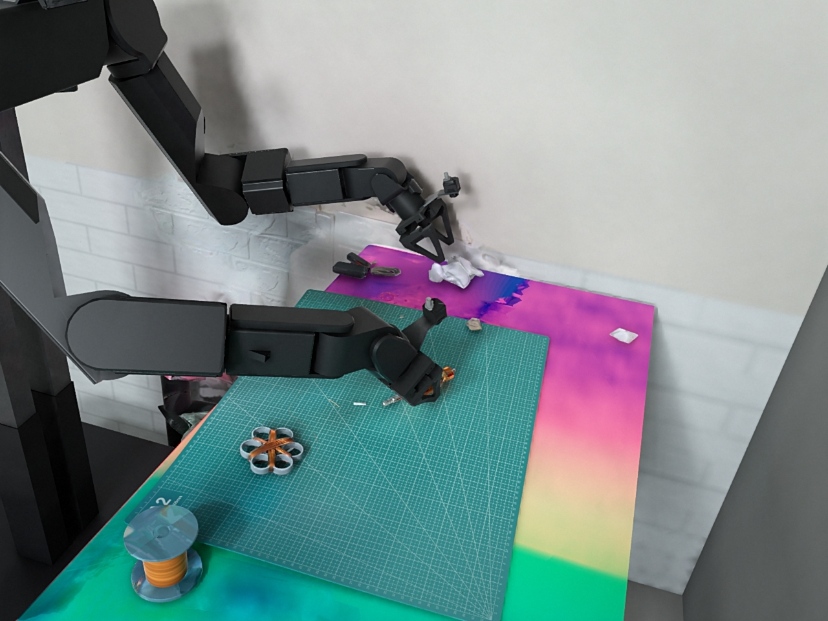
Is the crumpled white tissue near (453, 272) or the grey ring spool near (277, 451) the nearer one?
The closer one is the grey ring spool.
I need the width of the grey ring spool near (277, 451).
Close to 8.1 centimeters.
